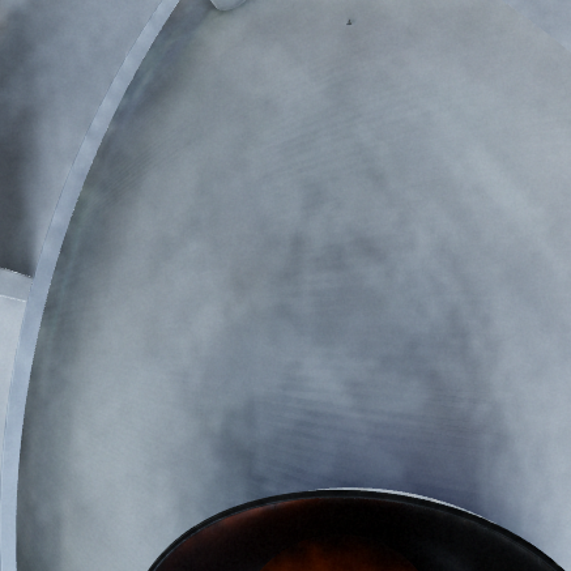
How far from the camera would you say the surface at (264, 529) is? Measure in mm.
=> about 146 mm
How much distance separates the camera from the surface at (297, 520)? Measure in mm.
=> about 148 mm
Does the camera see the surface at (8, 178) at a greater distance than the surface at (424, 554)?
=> yes
